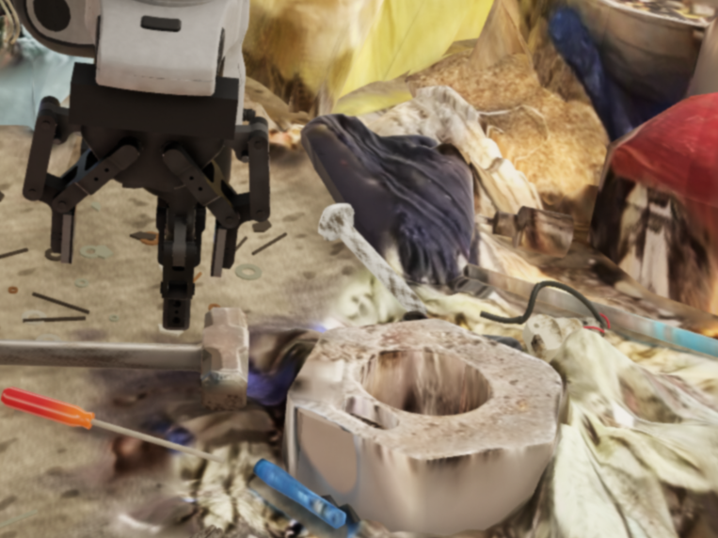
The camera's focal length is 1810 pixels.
Does the gap between the lens and the red container near <668, 181> exceed 0.9 m?
(a) No
(b) Yes
=> b
What's the distance to the golden brown mound near <540, 128> from the camera position?
(a) 0.92 m
(b) 1.90 m
=> b
From the camera's point of view, is the whitish grey rod near <338, 228> or the chunky block near <379, 446> farther away?
(a) the whitish grey rod
(b) the chunky block
=> a
If I'm looking through this camera, how far away is the sledgehammer near <231, 368>?
(a) 0.31 m
(b) 0.14 m
(c) 1.48 m
(d) 0.67 m
=> c
I need the actual distance from the red container near <668, 181> to the red handled screwdriver near <51, 407>, not the on-screen one.
(a) 5.35 m
(b) 1.27 m
(c) 2.61 m
(d) 0.62 m
=> d
Tell me how far it is between the whitish grey rod near <338, 228> and the chunky block near <379, 446>.
(a) 0.24 m
(b) 0.14 m
(c) 0.40 m
(d) 0.67 m
=> c
From where this photo was taken, how far away is the dark navy cloth near <431, 235>?
(a) 1.17 m
(b) 1.73 m
=> b
Range to the surface at <367, 255>?
(a) 1.18 m
(b) 0.57 m
(c) 1.70 m
(d) 0.82 m
=> c
